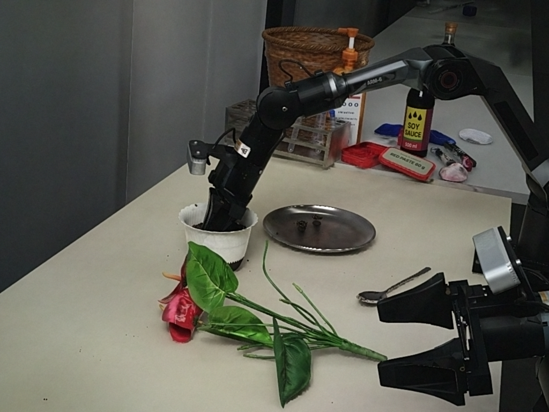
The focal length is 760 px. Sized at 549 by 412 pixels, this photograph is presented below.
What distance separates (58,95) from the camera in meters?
1.68

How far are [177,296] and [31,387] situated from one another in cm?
22.2

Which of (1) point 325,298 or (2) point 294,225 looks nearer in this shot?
(1) point 325,298

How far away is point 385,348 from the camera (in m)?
1.02

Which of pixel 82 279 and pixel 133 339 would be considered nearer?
pixel 133 339

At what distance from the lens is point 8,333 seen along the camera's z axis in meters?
0.99

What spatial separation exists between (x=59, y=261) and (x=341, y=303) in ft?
1.46

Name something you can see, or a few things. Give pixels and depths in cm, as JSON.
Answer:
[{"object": "artificial anthurium plant", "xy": [199, 278], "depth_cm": 100.6}, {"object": "blue cloth", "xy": [391, 129], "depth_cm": 196.9}, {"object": "red tin", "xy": [364, 157], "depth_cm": 169.3}, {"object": "metal plate", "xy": [343, 237], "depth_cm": 135.7}, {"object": "test tube rack", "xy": [303, 151], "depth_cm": 174.4}]

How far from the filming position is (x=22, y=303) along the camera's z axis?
106.7 cm

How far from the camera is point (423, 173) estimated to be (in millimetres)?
1667

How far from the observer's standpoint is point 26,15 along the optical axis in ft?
4.95

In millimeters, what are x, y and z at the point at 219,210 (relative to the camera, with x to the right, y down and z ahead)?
(-86, 7, 1173)

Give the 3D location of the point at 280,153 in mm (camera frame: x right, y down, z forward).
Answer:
(13, -119, 1737)

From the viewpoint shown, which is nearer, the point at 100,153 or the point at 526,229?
the point at 526,229

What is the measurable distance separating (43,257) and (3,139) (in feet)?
1.16

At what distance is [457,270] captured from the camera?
1.27 meters

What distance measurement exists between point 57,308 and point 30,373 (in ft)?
0.52

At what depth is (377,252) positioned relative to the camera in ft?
4.31
